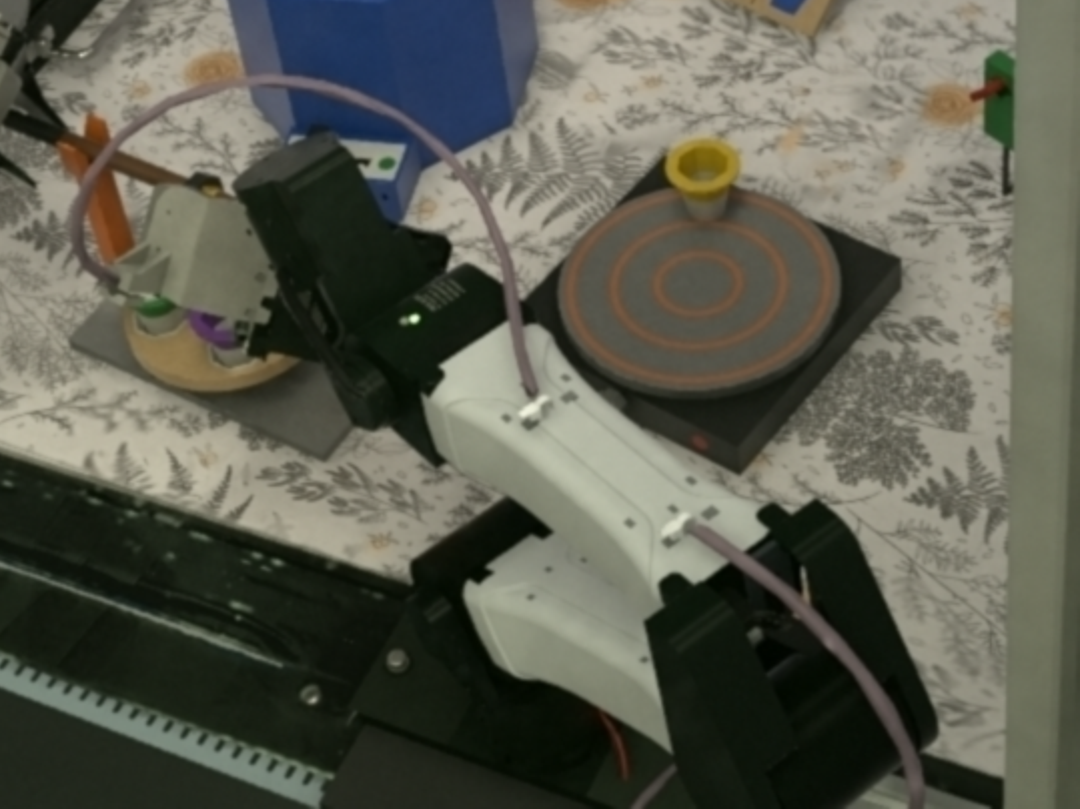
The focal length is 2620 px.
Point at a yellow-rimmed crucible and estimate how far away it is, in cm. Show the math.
Pixel: (704, 201)
Edge pixels: (687, 206), (712, 140)
Apparent size = sqrt((712 - 687)^2 + (206 - 140)^2) = 71 px
Physical size ≈ 4.3 cm
Distance from the camera = focal length * physical size / apparent size = 2620 * 4.3 / 71 = 158.7 cm
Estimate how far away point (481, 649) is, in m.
1.285
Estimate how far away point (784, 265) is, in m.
1.566
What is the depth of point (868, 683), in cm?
101.8
